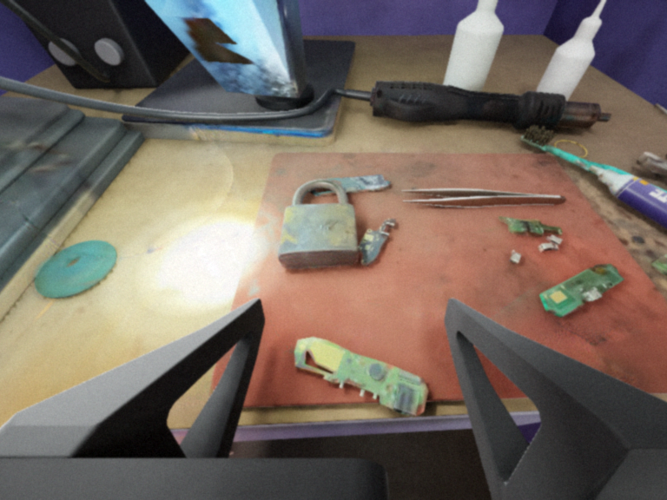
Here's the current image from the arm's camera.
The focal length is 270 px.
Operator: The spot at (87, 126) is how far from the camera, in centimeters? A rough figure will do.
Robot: approximately 26 centimeters
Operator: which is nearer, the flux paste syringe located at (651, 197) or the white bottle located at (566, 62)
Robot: the flux paste syringe
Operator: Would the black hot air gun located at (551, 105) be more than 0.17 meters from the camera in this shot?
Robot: yes
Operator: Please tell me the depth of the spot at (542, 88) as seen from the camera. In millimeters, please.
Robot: approximately 265 millimeters
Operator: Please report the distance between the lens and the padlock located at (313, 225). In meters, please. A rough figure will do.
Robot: approximately 0.16 meters
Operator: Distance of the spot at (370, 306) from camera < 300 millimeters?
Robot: yes
